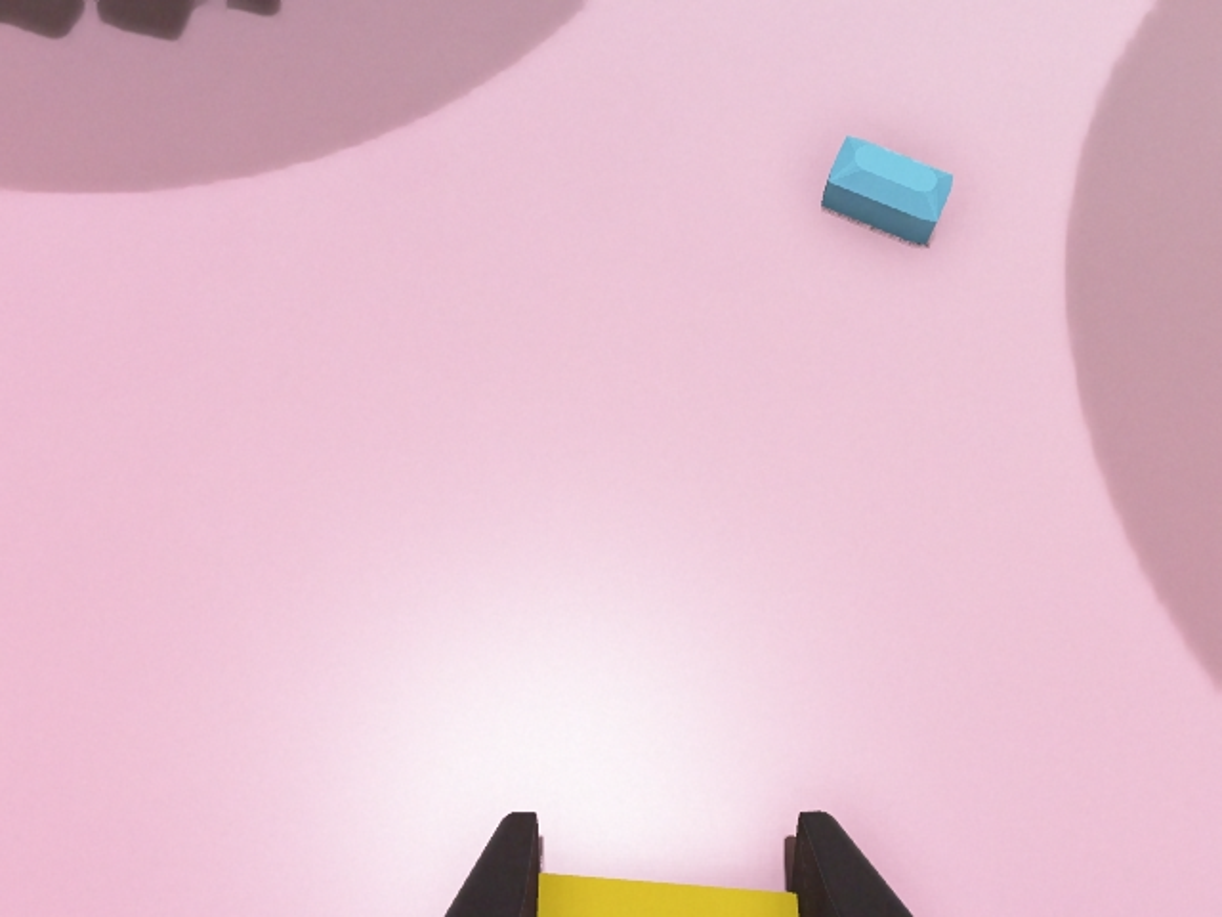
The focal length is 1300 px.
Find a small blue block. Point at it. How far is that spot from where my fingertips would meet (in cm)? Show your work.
Where the fingertips would meet: at (666, 853), depth ~ 13.4 cm
Small blue block: at (904, 205), depth ~ 16.2 cm
Forward = object depth - fingertip depth = 16.2 - 13.4 = 2.8 cm
Right of the fingertips ~ 3.1 cm
Down from the fingertips ~ -7.2 cm
Distance = sqrt(forward**2 + right**2 + down**2) = sqrt(2.8**2 + 3.1**2 + (-7.2)**2) = 8.3 cm
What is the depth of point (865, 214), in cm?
16.7
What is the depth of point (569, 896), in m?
0.131
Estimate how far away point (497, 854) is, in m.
0.119
